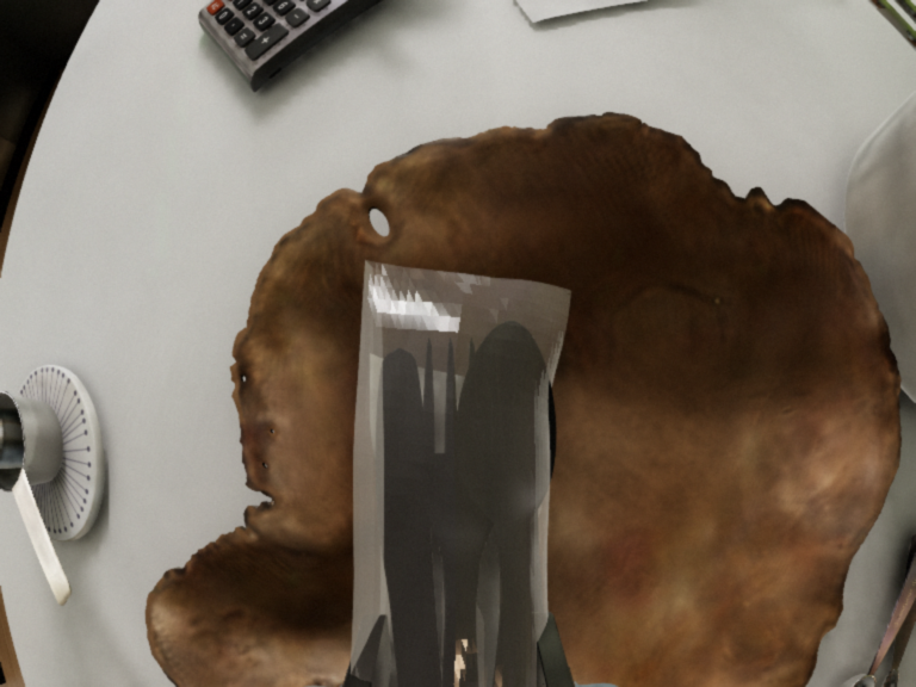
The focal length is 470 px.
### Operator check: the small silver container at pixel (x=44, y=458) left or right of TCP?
Left.

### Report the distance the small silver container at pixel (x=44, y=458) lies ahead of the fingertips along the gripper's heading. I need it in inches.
2.4 inches.

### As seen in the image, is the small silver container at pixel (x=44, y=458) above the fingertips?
Yes.

